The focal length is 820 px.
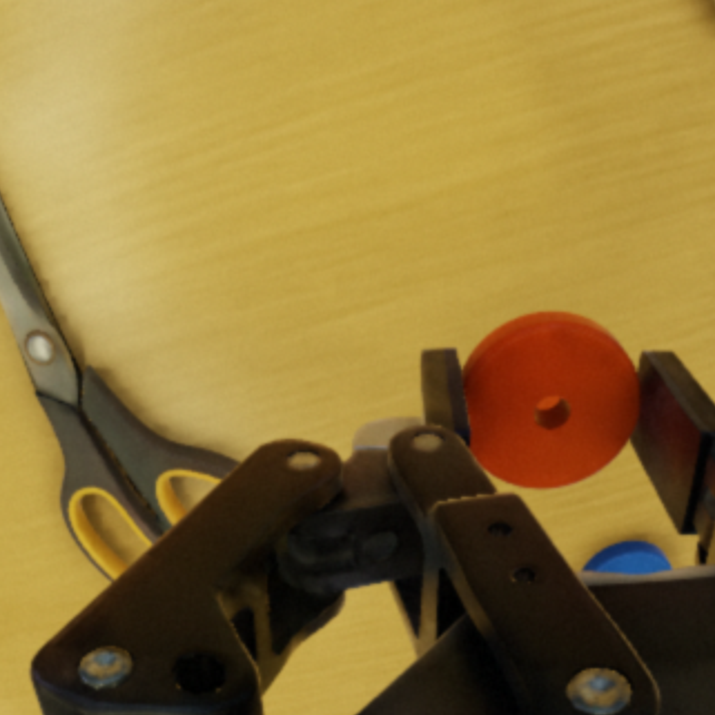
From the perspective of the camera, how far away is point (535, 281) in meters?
0.256

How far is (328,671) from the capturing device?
0.331m

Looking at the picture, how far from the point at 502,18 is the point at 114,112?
0.121m

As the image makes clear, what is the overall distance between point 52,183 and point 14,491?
124 millimetres

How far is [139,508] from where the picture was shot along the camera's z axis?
287 millimetres

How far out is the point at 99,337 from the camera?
0.879ft

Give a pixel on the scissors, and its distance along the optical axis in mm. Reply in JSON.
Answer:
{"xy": [54, 388], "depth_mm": 268}

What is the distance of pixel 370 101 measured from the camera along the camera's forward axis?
23.3 cm

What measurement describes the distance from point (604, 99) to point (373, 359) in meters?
0.111

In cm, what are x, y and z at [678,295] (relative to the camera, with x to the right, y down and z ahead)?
(10.6, -1.9, 25.7)

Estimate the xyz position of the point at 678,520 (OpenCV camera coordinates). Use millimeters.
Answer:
(58, 30, 139)

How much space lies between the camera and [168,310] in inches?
10.36

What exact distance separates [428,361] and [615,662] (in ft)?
0.299

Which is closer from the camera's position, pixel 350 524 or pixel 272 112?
pixel 350 524

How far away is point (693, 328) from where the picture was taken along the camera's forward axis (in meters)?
0.262

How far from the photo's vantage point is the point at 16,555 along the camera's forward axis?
1.020ft

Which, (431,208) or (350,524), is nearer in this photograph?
(350,524)
